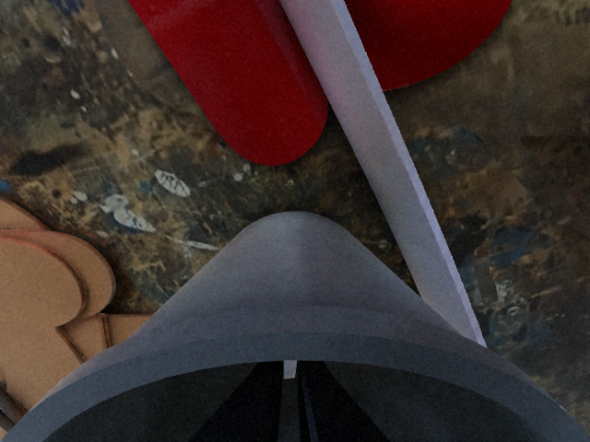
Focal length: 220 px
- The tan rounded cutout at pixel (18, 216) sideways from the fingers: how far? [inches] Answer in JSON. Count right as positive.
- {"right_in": -6.4}
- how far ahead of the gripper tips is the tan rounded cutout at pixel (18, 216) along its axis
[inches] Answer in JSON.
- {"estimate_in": 1.8}
